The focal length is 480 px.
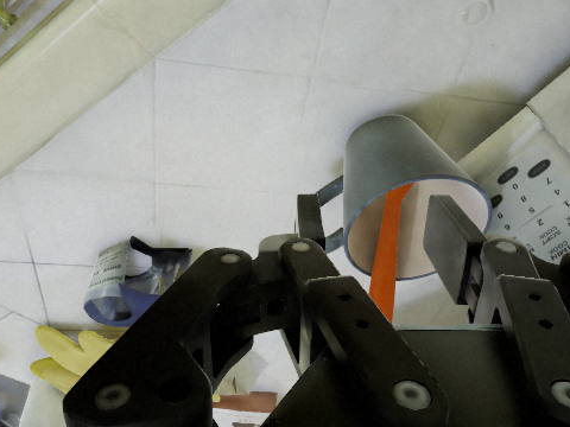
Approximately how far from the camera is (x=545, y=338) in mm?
88

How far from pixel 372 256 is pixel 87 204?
240 mm

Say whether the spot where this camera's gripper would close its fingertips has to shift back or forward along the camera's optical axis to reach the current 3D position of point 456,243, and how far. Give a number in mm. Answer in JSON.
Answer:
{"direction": "back", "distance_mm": 31}

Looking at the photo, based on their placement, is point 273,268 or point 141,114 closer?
point 273,268

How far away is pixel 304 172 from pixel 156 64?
146 millimetres

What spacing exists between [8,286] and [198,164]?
23.9cm

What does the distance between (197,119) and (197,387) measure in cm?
30.3

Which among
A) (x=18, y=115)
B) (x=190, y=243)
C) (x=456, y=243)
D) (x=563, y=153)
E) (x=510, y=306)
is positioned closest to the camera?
(x=510, y=306)

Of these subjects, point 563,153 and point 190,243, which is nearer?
point 563,153

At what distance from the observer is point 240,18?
314mm

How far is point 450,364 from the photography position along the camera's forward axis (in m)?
0.090

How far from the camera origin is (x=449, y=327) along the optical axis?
10.0 centimetres

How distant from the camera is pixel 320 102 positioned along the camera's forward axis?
0.363m

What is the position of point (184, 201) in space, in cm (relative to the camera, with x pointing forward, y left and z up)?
(41.6, 8.6, 1.1)

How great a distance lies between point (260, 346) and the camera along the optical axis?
1.903 feet

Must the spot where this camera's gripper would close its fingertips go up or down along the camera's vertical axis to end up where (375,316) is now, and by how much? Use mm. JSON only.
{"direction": "down", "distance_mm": 17}

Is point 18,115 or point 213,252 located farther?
point 18,115

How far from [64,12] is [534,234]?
0.323 meters

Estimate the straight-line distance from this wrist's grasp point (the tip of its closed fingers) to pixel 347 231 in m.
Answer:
0.138

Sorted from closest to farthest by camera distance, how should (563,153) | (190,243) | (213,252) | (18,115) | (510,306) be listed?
(510,306), (213,252), (563,153), (18,115), (190,243)

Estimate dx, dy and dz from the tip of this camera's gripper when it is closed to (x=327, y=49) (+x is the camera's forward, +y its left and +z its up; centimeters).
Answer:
(16.0, 0.1, 11.6)

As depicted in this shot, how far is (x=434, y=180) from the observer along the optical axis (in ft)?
1.223

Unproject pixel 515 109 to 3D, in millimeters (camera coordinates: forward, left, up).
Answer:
(384, -184, 83)

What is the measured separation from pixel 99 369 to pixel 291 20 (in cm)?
28.3

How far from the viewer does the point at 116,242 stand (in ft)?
1.449

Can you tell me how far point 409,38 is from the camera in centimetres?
33.5

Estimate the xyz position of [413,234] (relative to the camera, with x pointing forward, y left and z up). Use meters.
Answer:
(0.371, -0.099, -0.016)
